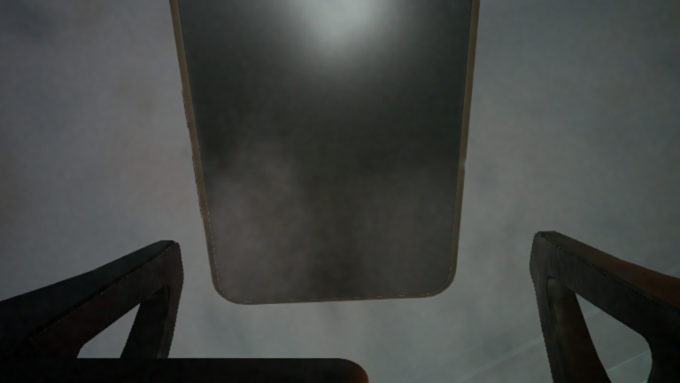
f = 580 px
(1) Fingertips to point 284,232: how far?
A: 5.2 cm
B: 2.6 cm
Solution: B
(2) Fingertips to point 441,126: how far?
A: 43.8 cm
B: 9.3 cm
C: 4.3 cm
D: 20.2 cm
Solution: C
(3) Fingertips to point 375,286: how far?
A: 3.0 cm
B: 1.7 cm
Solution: A
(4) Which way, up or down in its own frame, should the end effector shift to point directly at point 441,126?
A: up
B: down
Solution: A
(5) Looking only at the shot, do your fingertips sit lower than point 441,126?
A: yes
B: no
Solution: A
